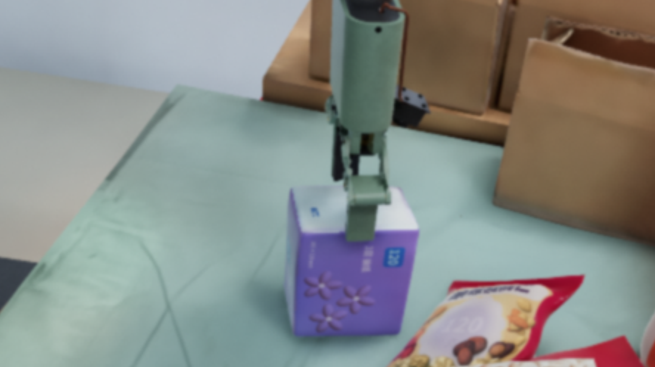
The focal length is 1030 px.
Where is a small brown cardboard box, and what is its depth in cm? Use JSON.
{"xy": [638, 134], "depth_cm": 104.5}
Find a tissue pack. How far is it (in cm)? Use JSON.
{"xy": [368, 273], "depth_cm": 88.2}
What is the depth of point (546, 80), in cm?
104.1
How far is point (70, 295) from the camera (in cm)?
91.7
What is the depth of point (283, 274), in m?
0.981
